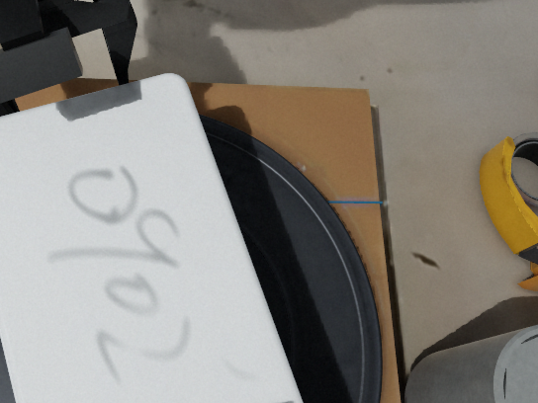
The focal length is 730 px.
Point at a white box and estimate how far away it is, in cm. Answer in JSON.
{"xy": [143, 195], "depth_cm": 42.2}
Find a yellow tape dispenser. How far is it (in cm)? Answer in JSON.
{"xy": [516, 209], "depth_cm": 77.7}
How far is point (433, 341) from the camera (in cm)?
77.1
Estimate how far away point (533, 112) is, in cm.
89.1
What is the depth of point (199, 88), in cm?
66.5
